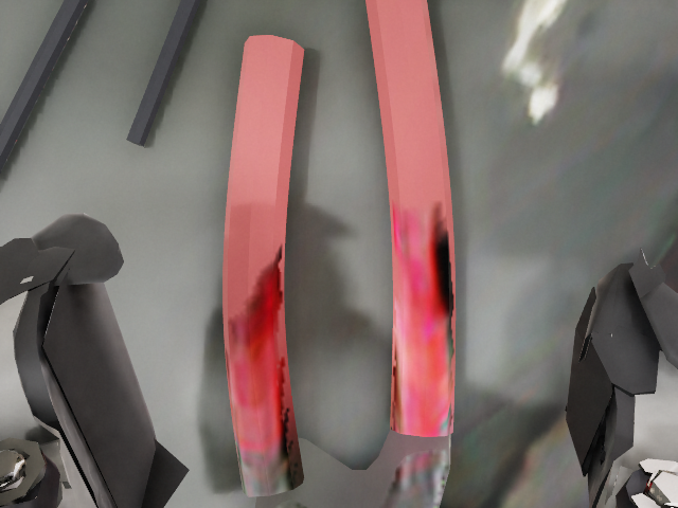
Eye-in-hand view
- Of the two, the point at (637, 321) and the thin dark rod at (17, 109), which is closest to the camera?
- It looks like the point at (637, 321) is nearer.
- Let me know the depth of the red handled cutter at (430, 374).
- Estimated at 14.8 centimetres.
- Given the point at (9, 108) and the point at (74, 242), return the one farther from the camera.
- It would be the point at (9, 108).
- Please determine whether the point at (430, 119) is closer to the camera than the point at (628, 452).
- no
- If you stretched a string from the thin dark rod at (17, 109) straight to the red handled cutter at (430, 374), how long would it be?
- That's roughly 11.5 centimetres.
- Find the depth of the point at (384, 112).
- It's about 15.7 centimetres away.
- From the viewpoint of this shot, is the point at (40, 274) under 5 centimetres away?
- no
- How far apart, point to point, are the point at (74, 242) and the point at (40, 274)?
- My estimate is 0.8 centimetres.
